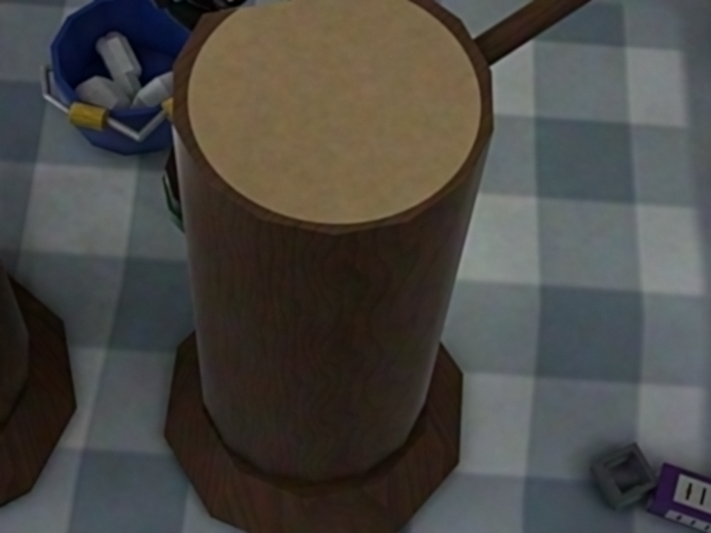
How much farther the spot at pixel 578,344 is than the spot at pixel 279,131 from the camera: 26.0cm.
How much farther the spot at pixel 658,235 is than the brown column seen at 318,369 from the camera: 21.8cm.
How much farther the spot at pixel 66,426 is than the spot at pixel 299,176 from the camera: 23.0cm.
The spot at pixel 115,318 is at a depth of 70.4cm.
